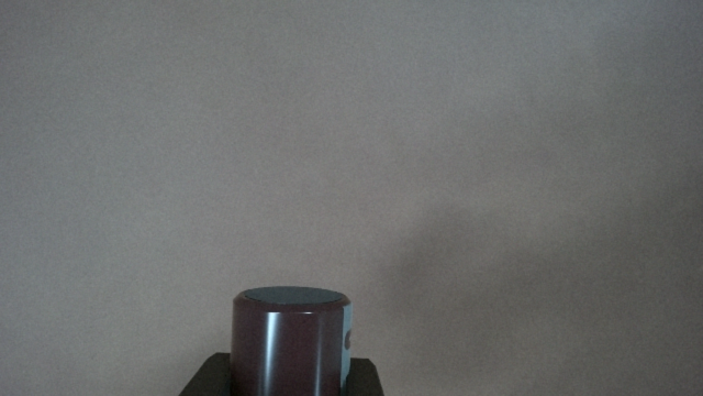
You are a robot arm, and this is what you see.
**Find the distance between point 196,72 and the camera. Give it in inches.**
9.2 in.

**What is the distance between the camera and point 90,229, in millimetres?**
231 mm.

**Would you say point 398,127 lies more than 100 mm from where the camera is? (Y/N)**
Y.

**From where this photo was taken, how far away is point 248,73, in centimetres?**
23.4 cm.

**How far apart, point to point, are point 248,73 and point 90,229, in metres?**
0.084 m.

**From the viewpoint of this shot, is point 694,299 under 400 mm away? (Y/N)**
Y.

